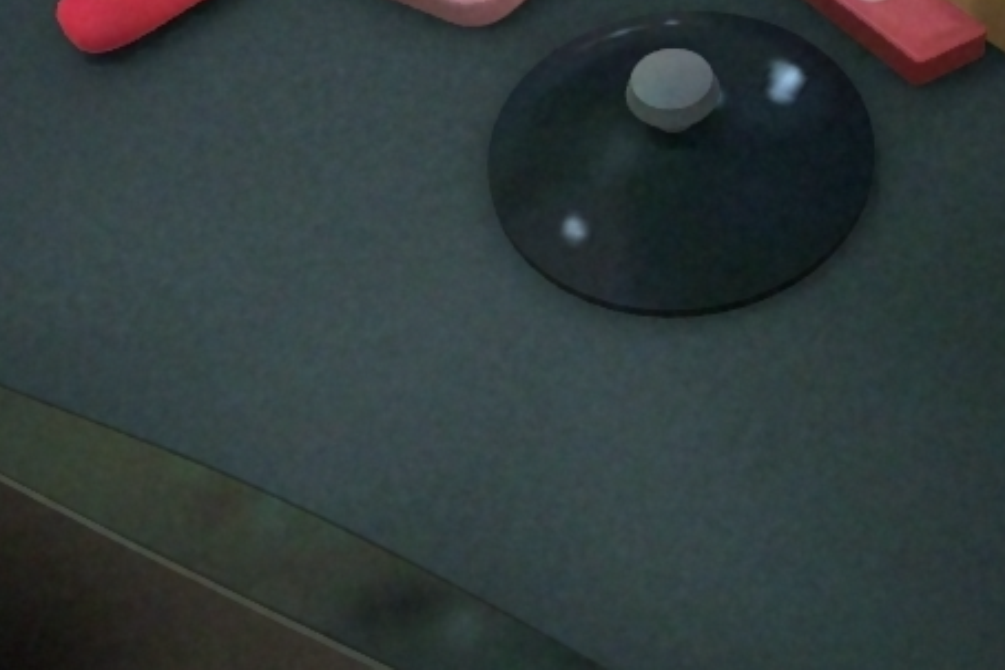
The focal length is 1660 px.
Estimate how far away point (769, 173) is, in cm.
49.1
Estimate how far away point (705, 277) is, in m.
0.48
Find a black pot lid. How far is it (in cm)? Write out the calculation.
Location: (609, 206)
Opposite edges: (487, 164), (874, 164)
Size in pixels = 874 - 487 = 387 px
True size ≈ 11.9 cm
Depth = focal length × true size / size in pixels = 1660 × 11.9 / 387 = 51.0 cm
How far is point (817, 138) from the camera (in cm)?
50.0
